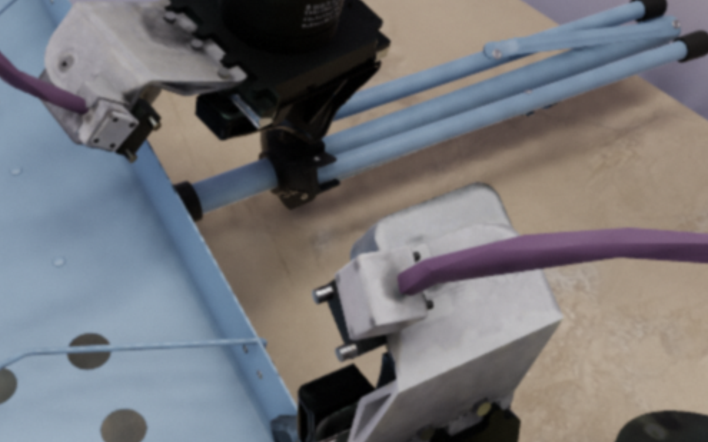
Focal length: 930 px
Question: The spot at pixel (600, 315) or the spot at pixel (291, 59): which one is nearer the camera?
1) the spot at pixel (600, 315)
2) the spot at pixel (291, 59)
Answer: 2

Question: the camera and the spot at pixel (341, 39) less than 0.85m apart?
1) Yes
2) No
Answer: 1

Question: Give me the range from the camera to the light blue music stand at (2, 188).
1) 0.109m
2) 0.471m
3) 0.227m
4) 0.980m
Answer: 2

